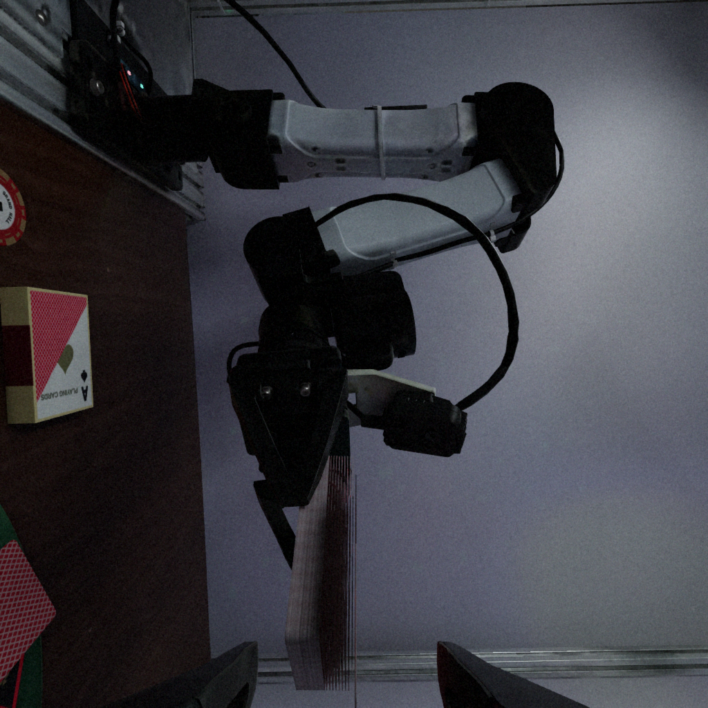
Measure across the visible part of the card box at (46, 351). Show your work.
True size ≈ 9.0 cm
Edge pixels: (43, 289), (50, 418)
Size in pixels = sqrt((50 - 43)^2 + (418 - 289)^2) = 129 px
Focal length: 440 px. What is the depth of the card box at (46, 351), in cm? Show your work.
Depth = focal length * true size / size in pixels = 440 * 9.0 / 129 = 30.7 cm
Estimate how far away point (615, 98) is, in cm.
66.4
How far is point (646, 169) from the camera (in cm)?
67.4
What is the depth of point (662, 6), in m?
0.651
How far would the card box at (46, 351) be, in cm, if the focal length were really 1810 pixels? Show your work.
Depth = focal length * true size / size in pixels = 1810 * 9.0 / 129 = 126.3 cm
